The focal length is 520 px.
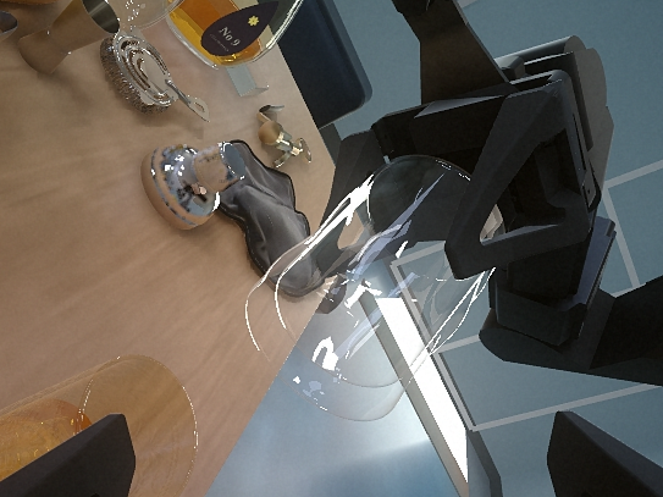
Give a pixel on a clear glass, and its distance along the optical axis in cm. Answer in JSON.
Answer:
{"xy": [388, 297], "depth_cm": 15.9}

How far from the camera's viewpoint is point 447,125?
23.6 centimetres

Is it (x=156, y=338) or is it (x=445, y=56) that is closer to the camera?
(x=445, y=56)

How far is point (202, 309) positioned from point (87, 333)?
0.141 m

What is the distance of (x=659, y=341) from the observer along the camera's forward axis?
409 millimetres

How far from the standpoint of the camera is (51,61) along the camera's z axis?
0.426 meters

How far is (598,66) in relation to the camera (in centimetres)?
29.4

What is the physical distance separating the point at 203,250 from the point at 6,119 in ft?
0.714

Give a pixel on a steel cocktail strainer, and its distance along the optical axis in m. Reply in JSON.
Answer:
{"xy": [158, 77], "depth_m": 0.547}

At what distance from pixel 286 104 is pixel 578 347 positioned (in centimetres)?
66.9

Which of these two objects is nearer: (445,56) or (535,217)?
(535,217)

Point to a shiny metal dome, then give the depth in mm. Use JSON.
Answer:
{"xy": [180, 172], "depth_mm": 495}

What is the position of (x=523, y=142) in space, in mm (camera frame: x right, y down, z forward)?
(71, -39, 191)

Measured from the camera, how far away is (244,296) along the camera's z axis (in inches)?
23.27

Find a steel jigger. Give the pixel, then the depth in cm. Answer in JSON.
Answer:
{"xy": [40, 49], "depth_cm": 41.7}

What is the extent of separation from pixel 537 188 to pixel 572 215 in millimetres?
18

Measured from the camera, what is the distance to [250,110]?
0.800 meters

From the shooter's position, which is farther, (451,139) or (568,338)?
(568,338)

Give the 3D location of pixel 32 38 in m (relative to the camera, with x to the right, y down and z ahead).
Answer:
(-0.239, -0.168, 0.418)

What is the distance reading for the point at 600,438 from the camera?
87 mm

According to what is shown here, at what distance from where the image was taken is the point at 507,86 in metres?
0.230
